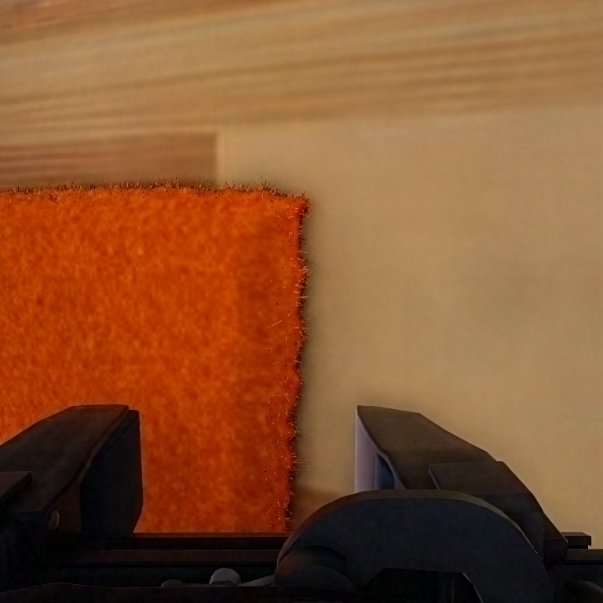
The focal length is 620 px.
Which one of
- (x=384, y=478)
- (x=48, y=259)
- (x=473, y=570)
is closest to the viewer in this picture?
(x=473, y=570)

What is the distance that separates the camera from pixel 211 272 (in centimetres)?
15.1

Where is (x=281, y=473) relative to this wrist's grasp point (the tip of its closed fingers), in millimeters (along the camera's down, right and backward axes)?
(11, 5, -30)

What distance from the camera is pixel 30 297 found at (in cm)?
17.7

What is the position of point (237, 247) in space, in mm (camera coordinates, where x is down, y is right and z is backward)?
(-13, -15, -147)

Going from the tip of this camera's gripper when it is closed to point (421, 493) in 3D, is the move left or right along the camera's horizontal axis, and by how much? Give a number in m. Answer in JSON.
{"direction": "right", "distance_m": 0.022}

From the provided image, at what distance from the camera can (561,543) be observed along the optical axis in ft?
0.253

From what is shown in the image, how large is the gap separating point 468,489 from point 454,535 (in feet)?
0.036

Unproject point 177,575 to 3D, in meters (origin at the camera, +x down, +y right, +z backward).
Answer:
(0.034, -0.015, -0.076)

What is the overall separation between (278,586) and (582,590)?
3.9cm

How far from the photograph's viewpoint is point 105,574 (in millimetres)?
76

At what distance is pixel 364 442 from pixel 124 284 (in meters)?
0.085

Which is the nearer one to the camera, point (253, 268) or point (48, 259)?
point (253, 268)

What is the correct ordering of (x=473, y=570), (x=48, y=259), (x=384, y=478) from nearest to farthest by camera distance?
(x=473, y=570), (x=384, y=478), (x=48, y=259)

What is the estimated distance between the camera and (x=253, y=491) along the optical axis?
0.153 metres

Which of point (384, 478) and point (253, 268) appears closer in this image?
point (384, 478)

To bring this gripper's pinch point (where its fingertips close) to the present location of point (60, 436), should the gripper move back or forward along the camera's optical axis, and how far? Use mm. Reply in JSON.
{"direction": "back", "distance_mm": 24}

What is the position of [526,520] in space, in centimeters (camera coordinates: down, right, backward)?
(2.5, 2.6, -7.1)

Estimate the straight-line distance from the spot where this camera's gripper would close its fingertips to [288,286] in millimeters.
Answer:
43

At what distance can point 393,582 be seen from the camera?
0.250 feet

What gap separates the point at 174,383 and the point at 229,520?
0.037 m

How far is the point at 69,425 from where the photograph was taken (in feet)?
0.342

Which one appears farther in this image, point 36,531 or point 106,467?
point 106,467

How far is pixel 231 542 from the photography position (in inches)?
3.26

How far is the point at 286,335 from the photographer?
0.149m

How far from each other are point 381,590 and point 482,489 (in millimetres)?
18

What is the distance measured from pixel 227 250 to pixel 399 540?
95 mm
